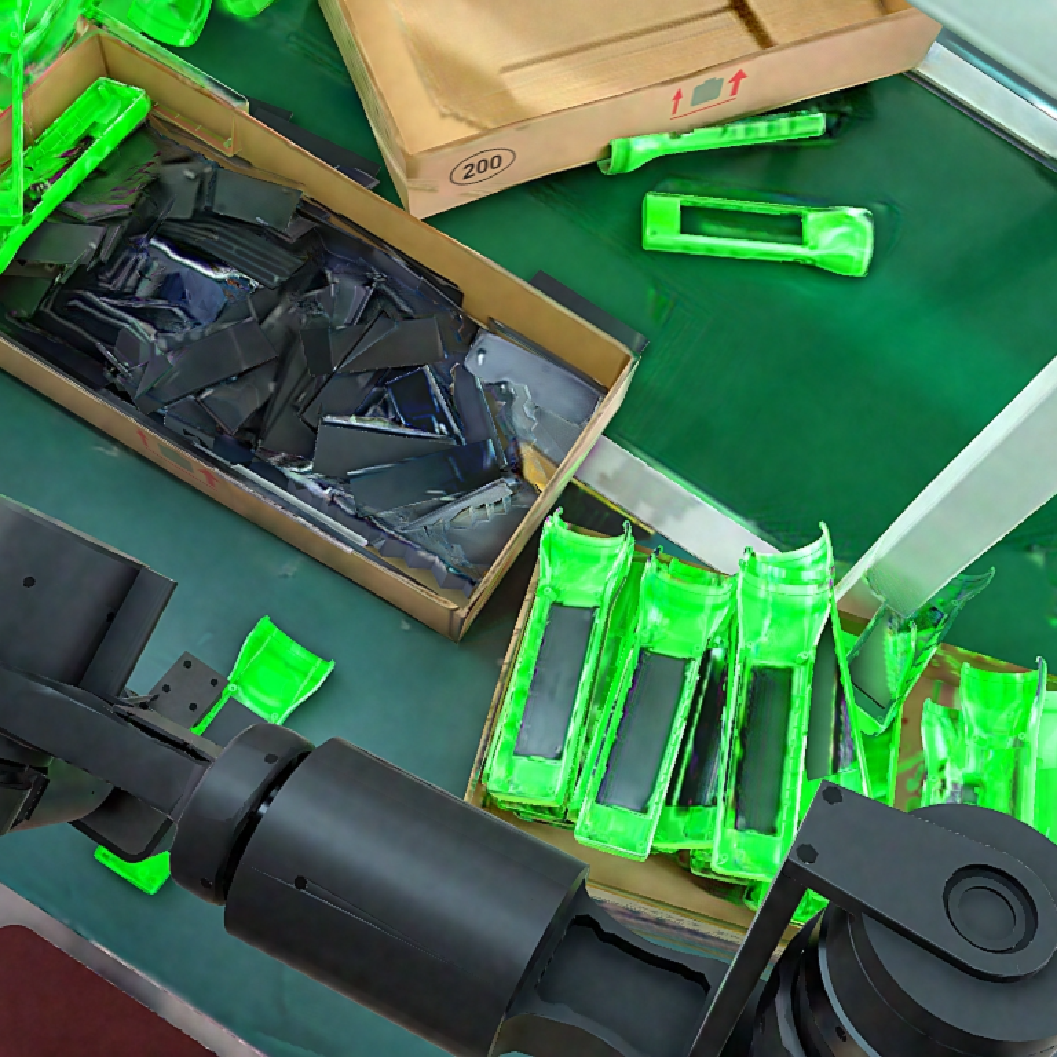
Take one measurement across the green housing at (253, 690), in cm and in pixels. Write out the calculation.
True size ≈ 4.3 cm
Endpoints: (230, 674), (289, 714)
Size in pixels = √((289 - 230)² + (714 - 674)²) = 71 px
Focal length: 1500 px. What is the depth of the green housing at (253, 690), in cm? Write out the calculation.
Distance = focal length · true size / size in pixels = 1500 · 4.3 / 71 = 90.8 cm
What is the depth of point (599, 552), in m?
0.89
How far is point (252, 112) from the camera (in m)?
1.04
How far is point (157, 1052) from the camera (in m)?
1.47
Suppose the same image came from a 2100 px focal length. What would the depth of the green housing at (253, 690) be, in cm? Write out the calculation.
Distance = focal length · true size / size in pixels = 2100 · 4.3 / 71 = 127.2 cm
